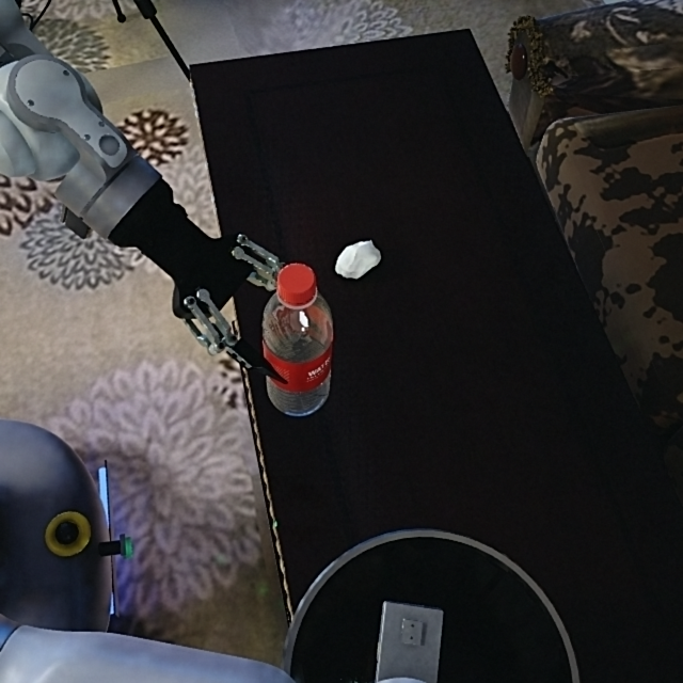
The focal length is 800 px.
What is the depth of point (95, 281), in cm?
201.6
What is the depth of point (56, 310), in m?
1.97
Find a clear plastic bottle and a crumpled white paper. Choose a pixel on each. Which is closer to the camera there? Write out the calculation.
Clear plastic bottle: pixel (285, 327), depth ~ 65.5 cm
Crumpled white paper: pixel (354, 264), depth ~ 103.2 cm
Comparison: 65.5 < 103.2
Closer: clear plastic bottle
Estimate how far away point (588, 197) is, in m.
1.68
